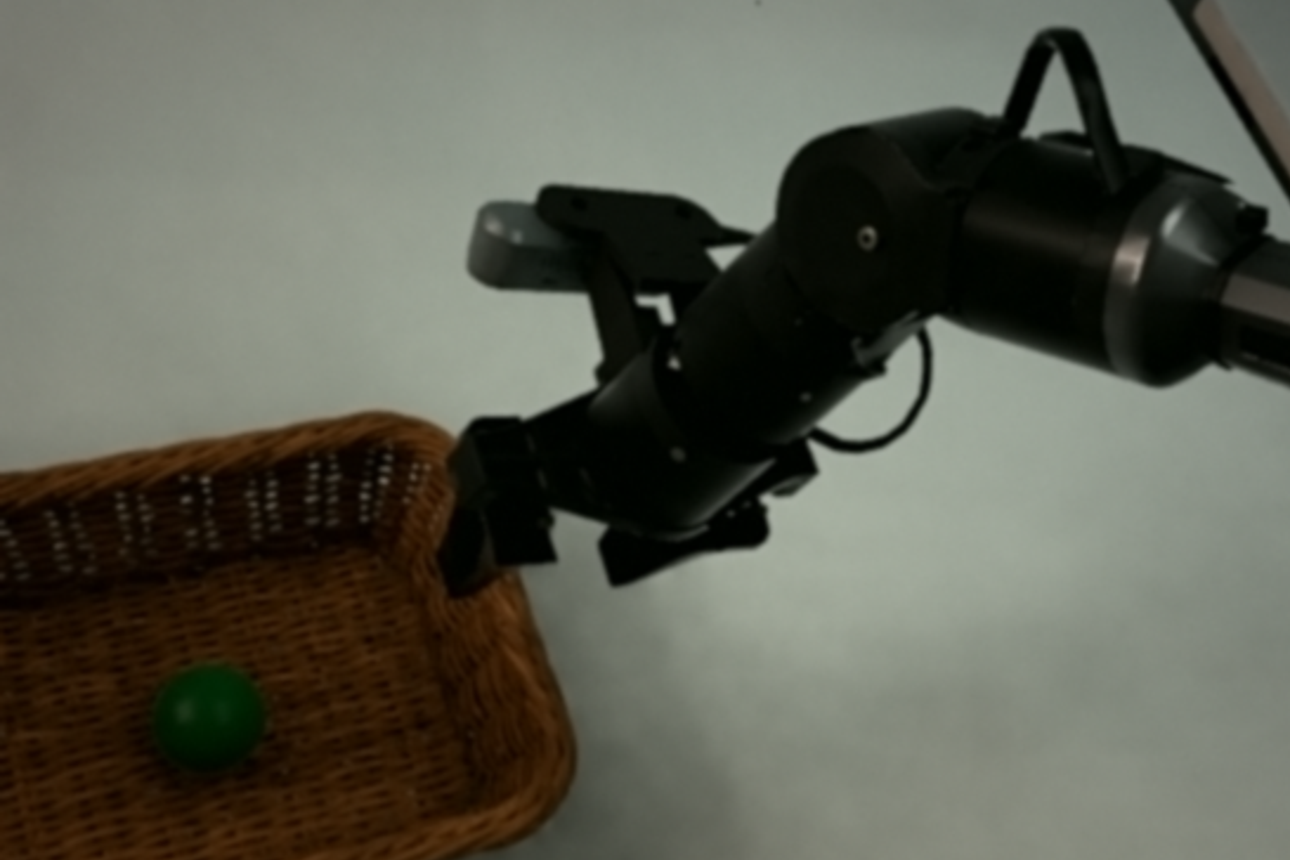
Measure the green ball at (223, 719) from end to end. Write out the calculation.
Physical span ≈ 4.2 cm
Edges: (151, 719), (266, 719)
Apparent span = 266 - 151 = 115 px
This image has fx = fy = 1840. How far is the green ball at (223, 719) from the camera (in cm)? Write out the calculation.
Distance = focal length · physical span / apparent span = 1840 · 4.2 / 115 = 67.2 cm
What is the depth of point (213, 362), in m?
0.837
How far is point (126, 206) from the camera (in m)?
0.870
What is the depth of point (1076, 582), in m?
0.909
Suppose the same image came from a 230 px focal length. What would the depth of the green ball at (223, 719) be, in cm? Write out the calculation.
Distance = focal length · physical span / apparent span = 230 · 4.2 / 115 = 8.4 cm
